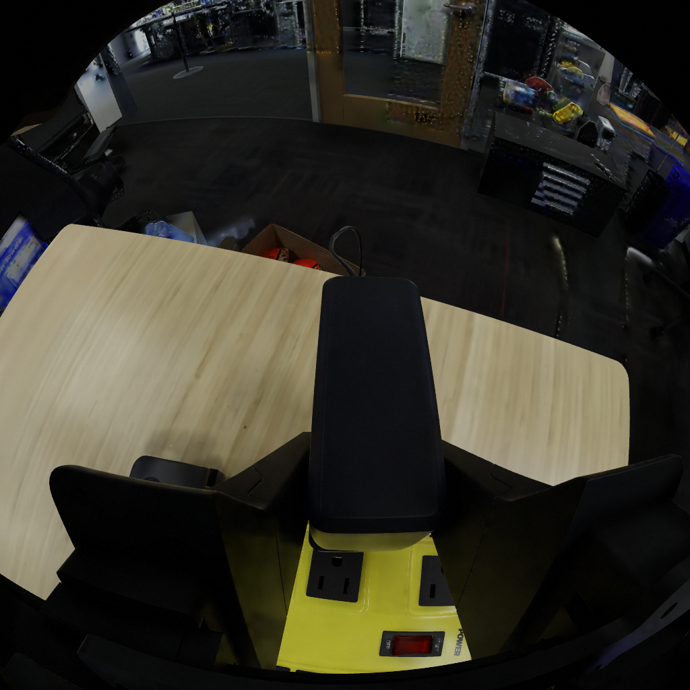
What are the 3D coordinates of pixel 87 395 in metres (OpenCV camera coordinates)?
(-0.219, 0.043, 0.232)

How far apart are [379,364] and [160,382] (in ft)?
0.712

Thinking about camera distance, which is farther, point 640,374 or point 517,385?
point 640,374

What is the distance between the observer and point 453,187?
5.234ft

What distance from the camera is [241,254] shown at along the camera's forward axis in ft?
0.960

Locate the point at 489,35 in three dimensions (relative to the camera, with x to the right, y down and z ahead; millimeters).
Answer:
(712, -1525, 1079)

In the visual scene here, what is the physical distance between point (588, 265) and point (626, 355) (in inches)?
19.33

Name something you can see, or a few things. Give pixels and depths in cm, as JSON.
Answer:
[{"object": "black power adapter", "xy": [354, 467], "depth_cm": 6.8}, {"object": "red rocker switch", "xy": [422, 644], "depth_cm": 12.3}]

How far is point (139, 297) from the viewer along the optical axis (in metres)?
0.275

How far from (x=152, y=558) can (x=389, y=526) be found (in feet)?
0.148

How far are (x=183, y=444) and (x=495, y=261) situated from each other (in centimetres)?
144.9

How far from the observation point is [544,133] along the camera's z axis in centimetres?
133.8

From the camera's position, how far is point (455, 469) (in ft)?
0.240

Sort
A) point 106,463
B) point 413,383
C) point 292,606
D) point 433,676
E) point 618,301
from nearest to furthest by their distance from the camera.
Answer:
point 433,676, point 413,383, point 292,606, point 106,463, point 618,301

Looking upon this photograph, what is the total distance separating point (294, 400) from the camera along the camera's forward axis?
231 millimetres

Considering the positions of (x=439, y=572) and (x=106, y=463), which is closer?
(x=439, y=572)

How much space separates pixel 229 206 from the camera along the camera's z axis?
61.79 inches

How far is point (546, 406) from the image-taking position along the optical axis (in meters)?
0.224
